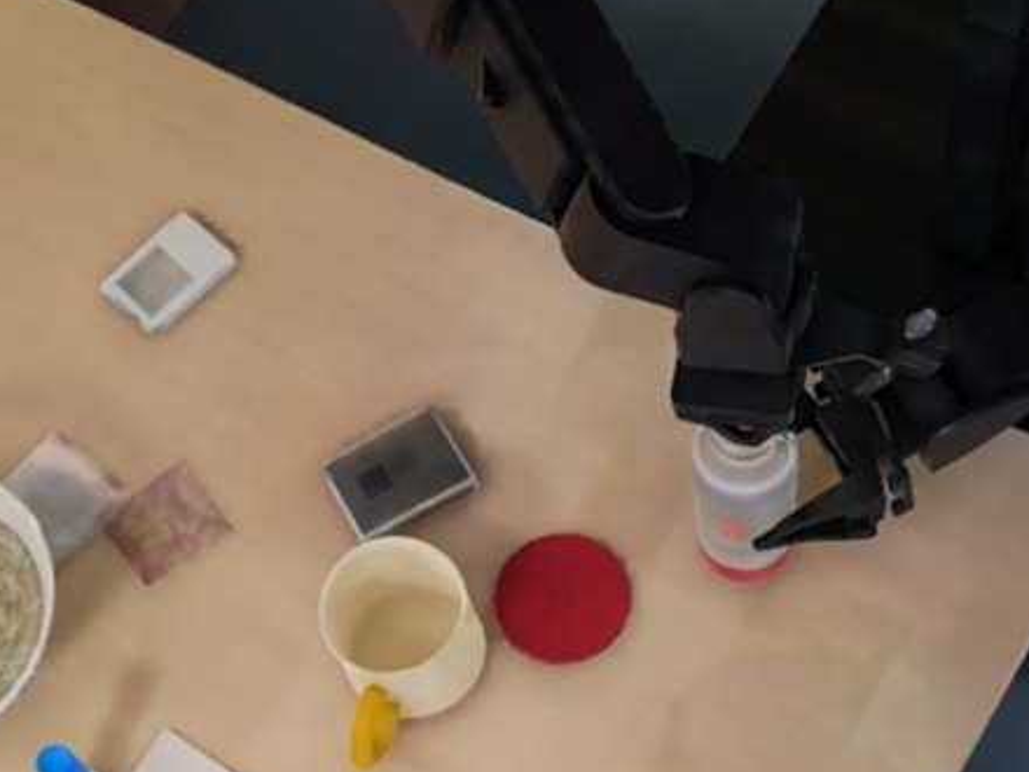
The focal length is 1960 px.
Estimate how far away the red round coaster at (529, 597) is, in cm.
132.5
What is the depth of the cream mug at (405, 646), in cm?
129.9
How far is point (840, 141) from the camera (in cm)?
200.8
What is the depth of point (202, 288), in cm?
147.5
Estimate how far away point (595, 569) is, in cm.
132.2
